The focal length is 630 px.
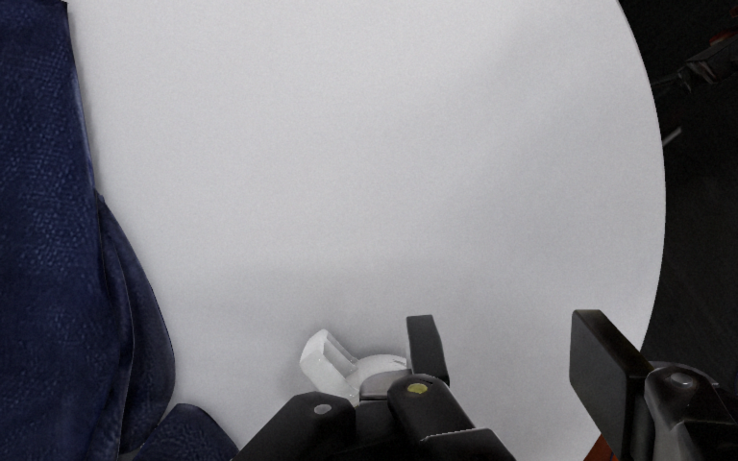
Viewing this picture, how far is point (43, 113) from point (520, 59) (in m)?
0.30

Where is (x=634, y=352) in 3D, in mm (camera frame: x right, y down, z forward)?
(59, 27, 140)

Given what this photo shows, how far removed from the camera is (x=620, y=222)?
438 mm

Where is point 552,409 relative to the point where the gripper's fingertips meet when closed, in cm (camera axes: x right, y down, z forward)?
(9.5, 9.7, 28.0)

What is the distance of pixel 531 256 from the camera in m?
0.43

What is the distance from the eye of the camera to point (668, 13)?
116.9 cm

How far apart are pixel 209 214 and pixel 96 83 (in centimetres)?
10.8

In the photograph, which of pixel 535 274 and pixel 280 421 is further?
pixel 535 274

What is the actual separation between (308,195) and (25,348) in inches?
7.55

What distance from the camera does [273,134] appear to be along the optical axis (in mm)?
410

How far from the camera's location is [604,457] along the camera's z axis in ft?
4.12

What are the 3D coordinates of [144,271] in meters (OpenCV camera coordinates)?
(-0.147, 0.027, 0.414)

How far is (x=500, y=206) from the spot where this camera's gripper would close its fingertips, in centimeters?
26.9

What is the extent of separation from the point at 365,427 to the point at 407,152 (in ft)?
1.03

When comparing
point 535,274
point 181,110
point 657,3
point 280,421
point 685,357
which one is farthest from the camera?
point 685,357

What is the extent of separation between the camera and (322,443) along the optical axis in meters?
0.11

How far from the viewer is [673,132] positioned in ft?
3.92

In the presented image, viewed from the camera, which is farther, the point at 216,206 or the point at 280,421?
the point at 216,206

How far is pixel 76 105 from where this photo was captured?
14.92 inches

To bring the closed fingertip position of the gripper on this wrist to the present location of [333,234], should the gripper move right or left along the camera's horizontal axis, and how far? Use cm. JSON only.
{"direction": "left", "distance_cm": 5.9}

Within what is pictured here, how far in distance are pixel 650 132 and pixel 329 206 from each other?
22.5 centimetres

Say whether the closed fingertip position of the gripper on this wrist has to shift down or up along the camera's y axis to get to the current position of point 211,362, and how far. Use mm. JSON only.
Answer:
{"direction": "down", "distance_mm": 58}

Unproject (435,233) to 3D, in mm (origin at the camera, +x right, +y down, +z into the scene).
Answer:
(45, 2, 428)

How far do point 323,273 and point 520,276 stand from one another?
0.445 ft

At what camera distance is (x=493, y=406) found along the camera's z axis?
44.6 cm

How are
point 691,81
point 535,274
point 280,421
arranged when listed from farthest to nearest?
1. point 691,81
2. point 535,274
3. point 280,421

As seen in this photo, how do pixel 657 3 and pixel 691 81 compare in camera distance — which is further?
pixel 657 3
